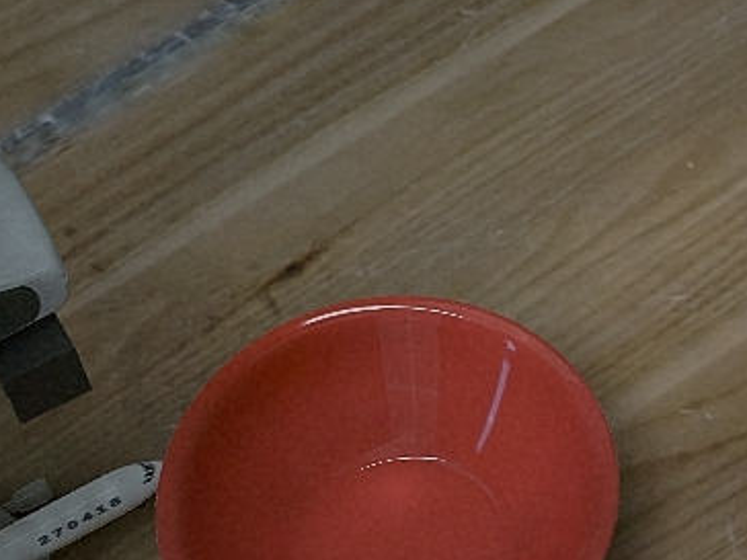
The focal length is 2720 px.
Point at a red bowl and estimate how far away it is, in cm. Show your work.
Location: (444, 558)
Edge pixels: (156, 500), (619, 500)
Span in the image = 619 - 156 = 463 px
Physical span ≈ 16.5 cm
Distance from the camera = focal length · physical span / span in the image = 2720 · 16.5 / 463 = 96.9 cm
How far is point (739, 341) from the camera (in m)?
1.060
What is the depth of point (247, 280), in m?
1.085
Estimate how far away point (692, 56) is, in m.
1.131
